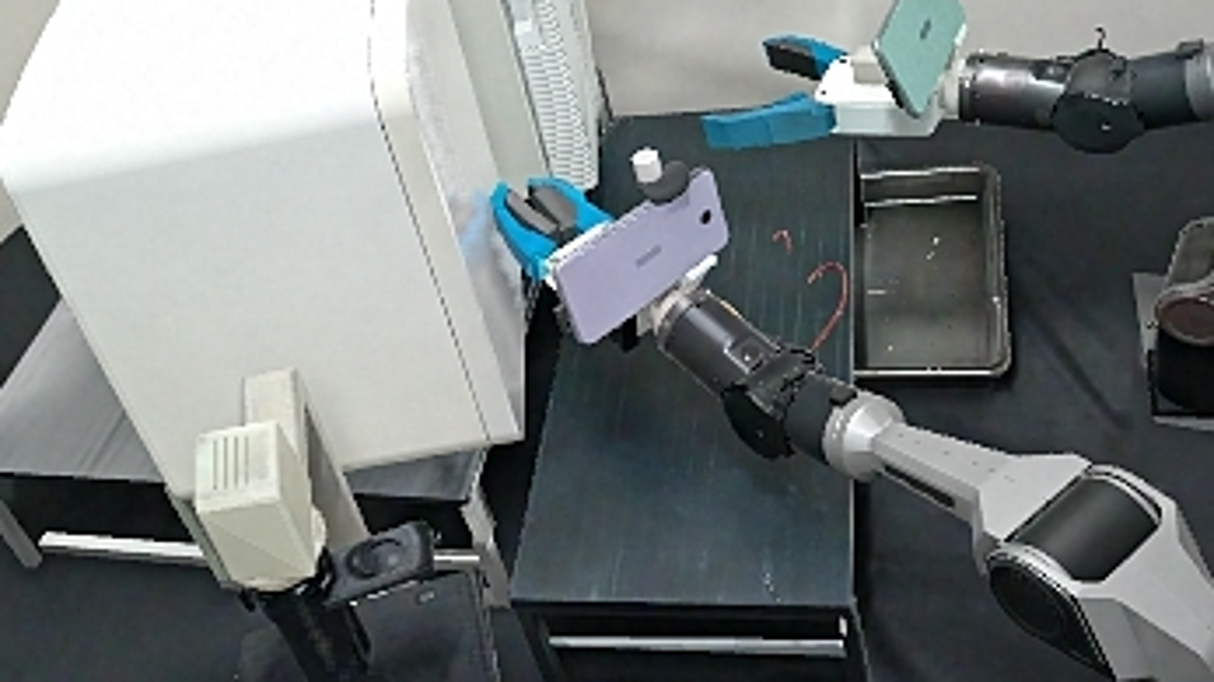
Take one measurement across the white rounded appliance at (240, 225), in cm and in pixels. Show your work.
True size ≈ 36.7 cm
Opposite edges: (45, 268), (496, 170)
Size in the image = √((496 - 45)² + (268 - 170)²) = 462 px
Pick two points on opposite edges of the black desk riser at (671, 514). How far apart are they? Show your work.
True size ≈ 24.8 cm
Opposite edges: (524, 511), (852, 519)
Size in the image = √((852 - 524)² + (519 - 511)²) = 328 px
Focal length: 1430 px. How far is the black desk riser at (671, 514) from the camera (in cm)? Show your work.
Depth = focal length × true size / size in the image = 1430 × 24.8 / 328 = 108.1 cm
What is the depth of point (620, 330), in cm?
107.7
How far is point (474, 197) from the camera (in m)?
1.118
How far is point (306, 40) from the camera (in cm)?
97.7
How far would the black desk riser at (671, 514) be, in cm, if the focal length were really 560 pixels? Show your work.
Depth = focal length × true size / size in the image = 560 × 24.8 / 328 = 42.3 cm
